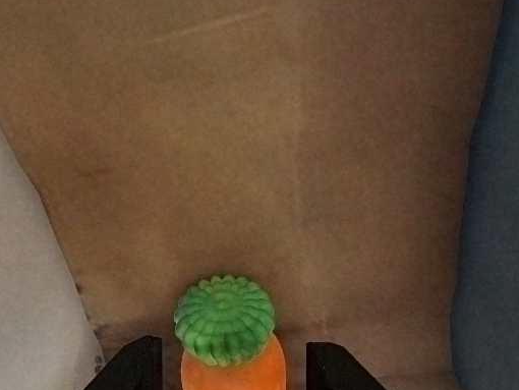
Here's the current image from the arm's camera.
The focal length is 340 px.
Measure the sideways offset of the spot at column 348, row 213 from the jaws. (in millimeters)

right: 42 millimeters

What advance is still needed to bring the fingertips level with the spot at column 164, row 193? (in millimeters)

about 5 millimeters

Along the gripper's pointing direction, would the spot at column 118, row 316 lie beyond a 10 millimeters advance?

yes

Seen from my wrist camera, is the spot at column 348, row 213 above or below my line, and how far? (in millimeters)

up: 51 millimeters

